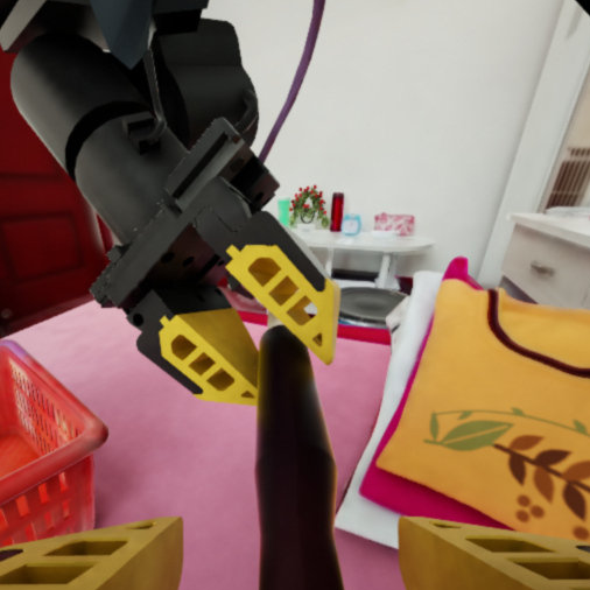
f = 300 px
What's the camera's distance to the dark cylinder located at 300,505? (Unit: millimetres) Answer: Roughly 67 millimetres
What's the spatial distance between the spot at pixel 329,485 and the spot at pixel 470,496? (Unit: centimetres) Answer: Roughly 15.1 centimetres
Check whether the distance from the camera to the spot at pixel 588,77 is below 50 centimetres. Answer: Nope
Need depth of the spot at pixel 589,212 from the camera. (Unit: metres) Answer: Roughly 0.942 metres
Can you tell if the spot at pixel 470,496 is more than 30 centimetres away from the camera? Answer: Nope
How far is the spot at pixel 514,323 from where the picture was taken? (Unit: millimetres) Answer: Roughly 308 millimetres
